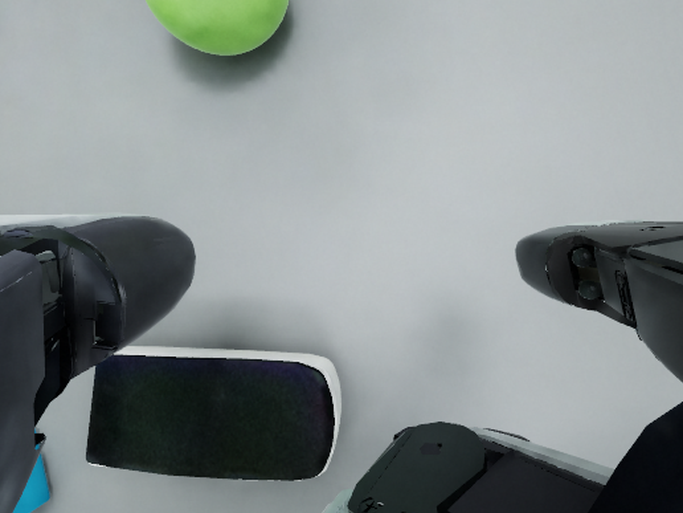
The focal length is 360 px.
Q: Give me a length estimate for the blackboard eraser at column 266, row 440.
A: 12.0cm
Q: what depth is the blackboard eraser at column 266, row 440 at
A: 16.1cm
